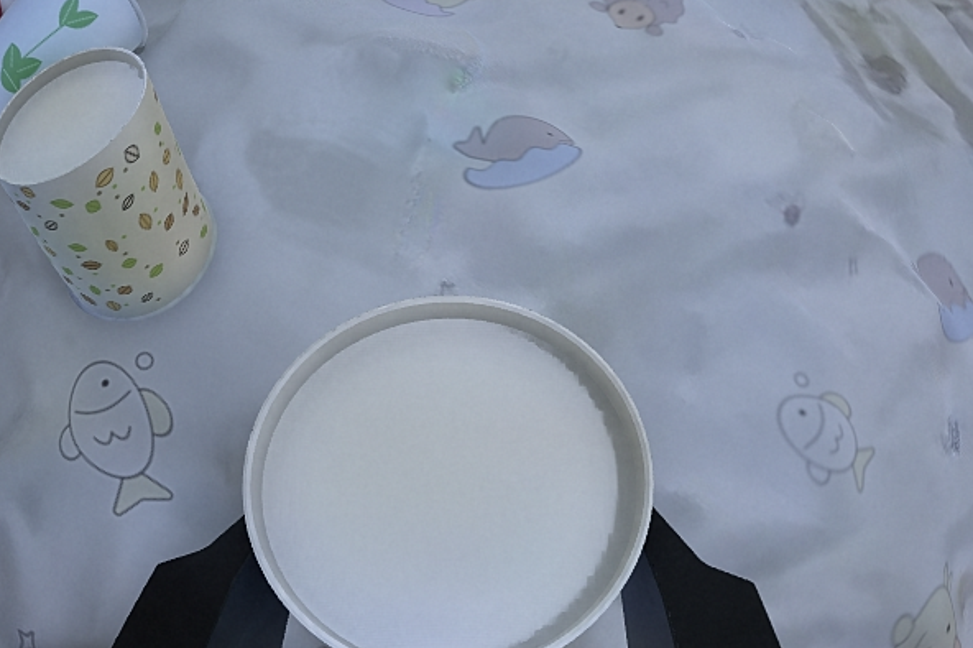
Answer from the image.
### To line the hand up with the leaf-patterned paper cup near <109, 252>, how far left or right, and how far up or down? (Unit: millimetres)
105 millimeters to the left and 28 millimeters up should do it.

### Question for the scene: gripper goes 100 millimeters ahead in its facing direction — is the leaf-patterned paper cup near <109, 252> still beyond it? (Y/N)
N

